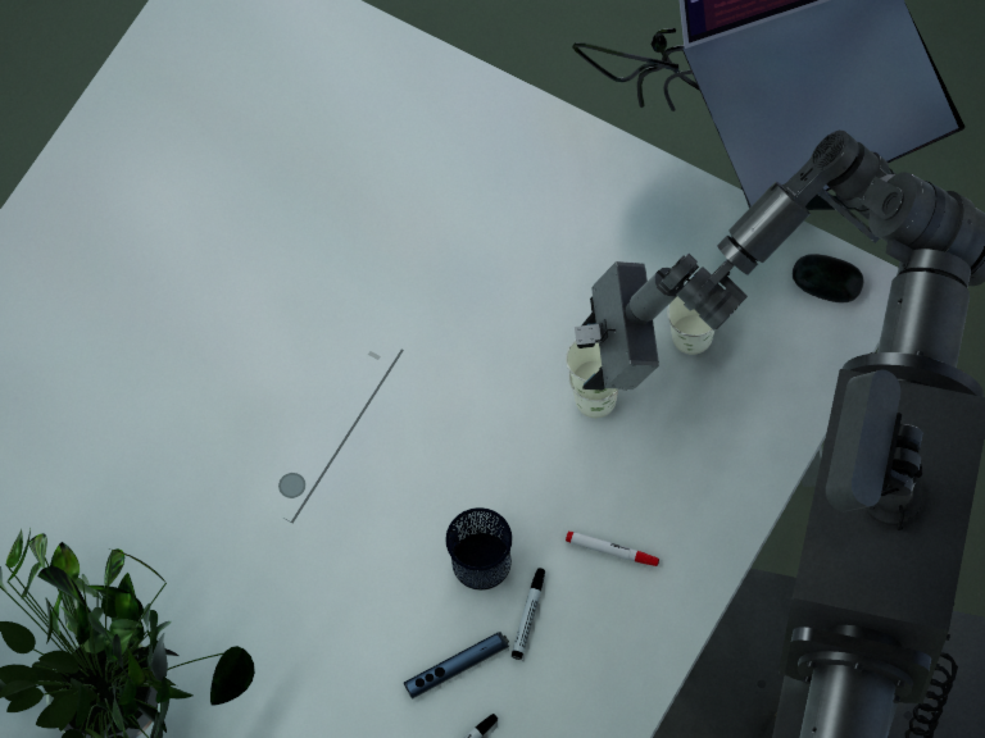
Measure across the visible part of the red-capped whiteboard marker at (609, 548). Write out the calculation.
Real size ≈ 10.0 cm
Opposite edges: (567, 535), (635, 556)
Size in the image = √((635 − 567)² + (556 − 535)²) = 71 px
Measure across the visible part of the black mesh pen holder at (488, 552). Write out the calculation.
Real size ≈ 8.5 cm
Opposite edges: (447, 549), (510, 549)
Size in the image = 510 − 447 = 63 px
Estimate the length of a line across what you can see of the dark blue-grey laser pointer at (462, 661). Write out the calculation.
Real size ≈ 15.5 cm
Opposite edges: (408, 690), (506, 638)
Size in the image = √((506 − 408)² + (690 − 638)²) = 111 px
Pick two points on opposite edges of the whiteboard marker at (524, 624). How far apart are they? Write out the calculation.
Real size ≈ 10.3 cm
Opposite edges: (515, 659), (535, 589)
Size in the image = √((535 − 515)² + (659 − 589)²) = 73 px
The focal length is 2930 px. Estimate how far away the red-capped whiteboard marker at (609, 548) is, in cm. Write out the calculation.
Depth = focal length × real size ÷ size in the image = 2930 × 10.0 ÷ 71 = 412.7 cm
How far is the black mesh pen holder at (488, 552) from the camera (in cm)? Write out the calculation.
Depth = focal length × real size ÷ size in the image = 2930 × 8.5 ÷ 63 = 395.3 cm
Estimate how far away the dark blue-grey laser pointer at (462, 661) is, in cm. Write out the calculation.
Depth = focal length × real size ÷ size in the image = 2930 × 15.5 ÷ 111 = 409.1 cm
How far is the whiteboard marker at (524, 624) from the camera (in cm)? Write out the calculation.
Depth = focal length × real size ÷ size in the image = 2930 × 10.3 ÷ 73 = 413.4 cm
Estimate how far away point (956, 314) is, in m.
3.414
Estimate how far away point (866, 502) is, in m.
3.092
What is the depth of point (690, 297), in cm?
380.3
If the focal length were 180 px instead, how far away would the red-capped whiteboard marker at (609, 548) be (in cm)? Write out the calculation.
Depth = focal length × real size ÷ size in the image = 180 × 10.0 ÷ 71 = 25.4 cm
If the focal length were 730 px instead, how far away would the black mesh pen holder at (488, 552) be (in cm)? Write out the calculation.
Depth = focal length × real size ÷ size in the image = 730 × 8.5 ÷ 63 = 98.5 cm
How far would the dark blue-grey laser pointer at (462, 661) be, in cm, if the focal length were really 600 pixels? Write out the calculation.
Depth = focal length × real size ÷ size in the image = 600 × 15.5 ÷ 111 = 83.8 cm
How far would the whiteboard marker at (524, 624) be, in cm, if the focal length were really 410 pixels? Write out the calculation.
Depth = focal length × real size ÷ size in the image = 410 × 10.3 ÷ 73 = 57.8 cm
